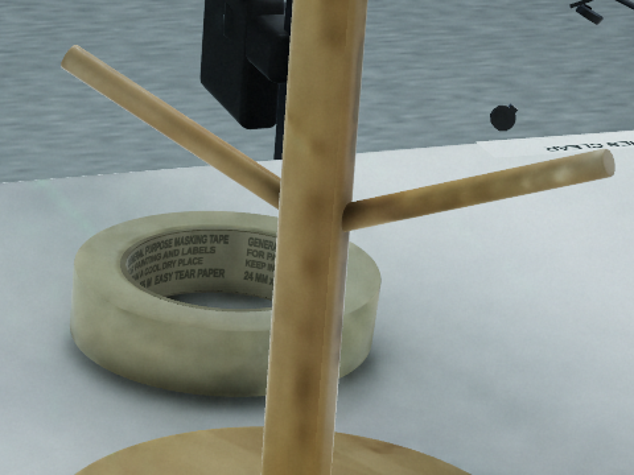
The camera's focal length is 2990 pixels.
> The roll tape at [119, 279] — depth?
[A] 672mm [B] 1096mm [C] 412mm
B
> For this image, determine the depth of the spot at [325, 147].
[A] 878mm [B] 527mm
A
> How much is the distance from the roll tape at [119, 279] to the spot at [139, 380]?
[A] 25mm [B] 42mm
B
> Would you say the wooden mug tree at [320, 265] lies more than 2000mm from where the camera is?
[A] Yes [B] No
B
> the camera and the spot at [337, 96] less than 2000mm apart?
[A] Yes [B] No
A
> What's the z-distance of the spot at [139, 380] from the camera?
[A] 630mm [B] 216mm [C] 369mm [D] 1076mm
D
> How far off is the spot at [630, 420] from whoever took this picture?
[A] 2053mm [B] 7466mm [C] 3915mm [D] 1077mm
D
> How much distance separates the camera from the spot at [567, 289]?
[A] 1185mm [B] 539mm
A
